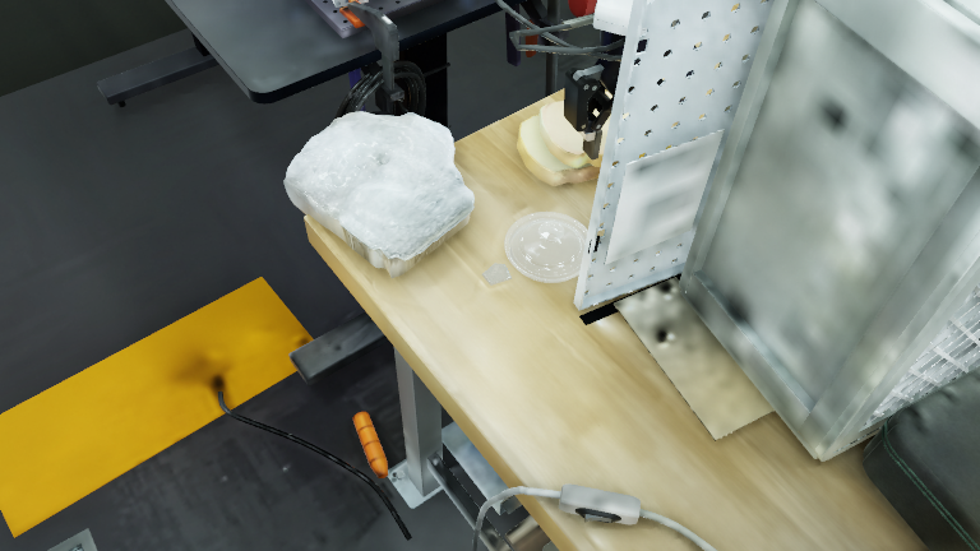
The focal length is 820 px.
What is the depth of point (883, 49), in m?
0.495
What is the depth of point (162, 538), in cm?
139.7
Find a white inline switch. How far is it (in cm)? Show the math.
Position in the image: (583, 504)
Opposite edges: (560, 499), (639, 515)
Span in pixels = √((639 − 560)² + (515 − 499)²) = 81 px
True span ≈ 6.4 cm
Depth = focal length × true span ÷ span in pixels = 820 × 6.4 ÷ 81 = 64.8 cm
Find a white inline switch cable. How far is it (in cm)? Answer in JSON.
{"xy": [545, 491], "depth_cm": 67.7}
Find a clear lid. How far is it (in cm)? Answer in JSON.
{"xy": [531, 249], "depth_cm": 83.0}
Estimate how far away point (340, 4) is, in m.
1.029
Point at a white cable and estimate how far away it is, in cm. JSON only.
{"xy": [650, 514], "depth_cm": 66.7}
